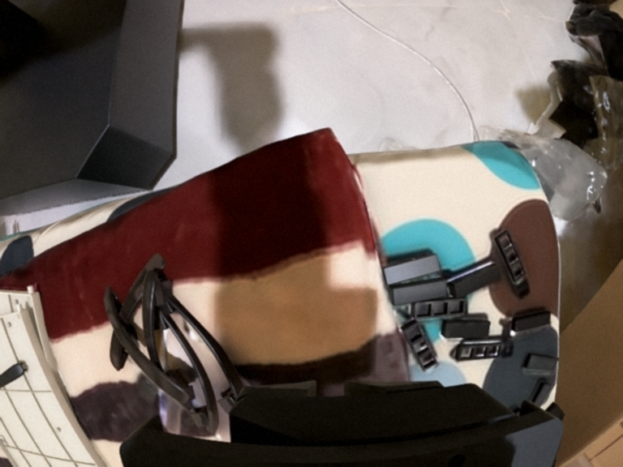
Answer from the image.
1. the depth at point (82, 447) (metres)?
Around 0.217 m
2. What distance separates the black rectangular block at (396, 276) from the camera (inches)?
Around 8.6 in
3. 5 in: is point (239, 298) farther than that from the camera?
Yes
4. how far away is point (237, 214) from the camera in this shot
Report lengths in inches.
Around 7.8 in
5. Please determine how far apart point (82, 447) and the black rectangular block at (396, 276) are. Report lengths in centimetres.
Around 37.5 cm
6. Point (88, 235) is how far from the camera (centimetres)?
Around 22.5 cm
